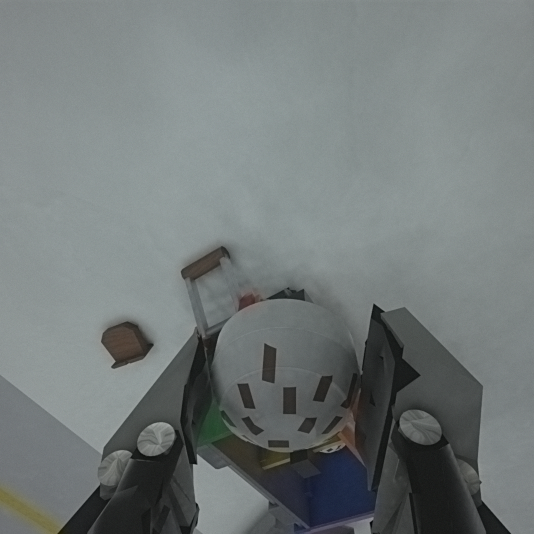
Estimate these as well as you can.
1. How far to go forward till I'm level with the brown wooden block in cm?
16.4cm
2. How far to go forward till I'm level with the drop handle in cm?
16.2cm
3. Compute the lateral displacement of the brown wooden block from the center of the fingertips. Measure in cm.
Left by 15.1cm
